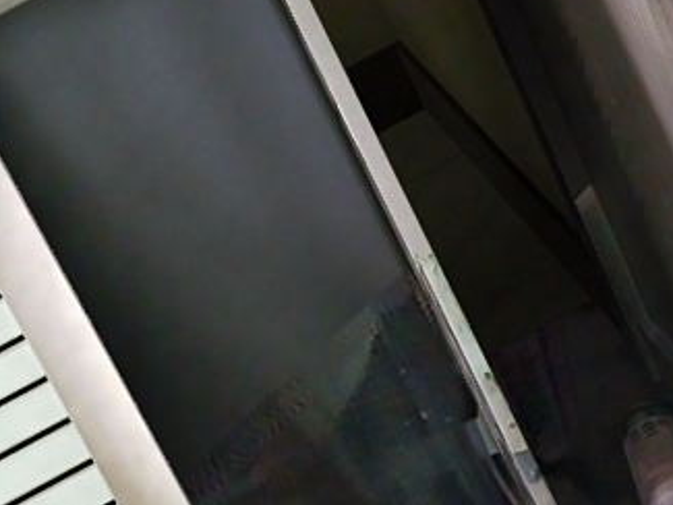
Operator: Less than 9.6ft between the lens and the spot at pixel <65, 417>? Return a boolean.
Robot: True
Operator: Farther one, the pipe seen at <647, 429> or the spot at pixel <23, 396>? Use a full sentence.
Robot: Of the pipe seen at <647, 429> and the spot at pixel <23, 396>, the one sitting further away is the pipe seen at <647, 429>.
Operator: For this image, determine the depth of the spot at pixel <59, 373>. In feet, please. Use a full sentence.
Robot: The distance from the camera to the spot at pixel <59, 373> is 5.2ft.
Operator: Tell me how far into the scene the spot at pixel <114, 375> sits, measured from the camera. In feet, please. Use a full sentence.
Robot: The distance between the camera and the spot at pixel <114, 375> comes out to 5.2ft.
Operator: Measure how much further back the spot at pixel <415, 50> is relative to the spot at pixel <572, 123>. In feet, please. Use a full sentence.
Robot: Measured from the camera, the spot at pixel <415, 50> sits behind the spot at pixel <572, 123> by 2.7ft.
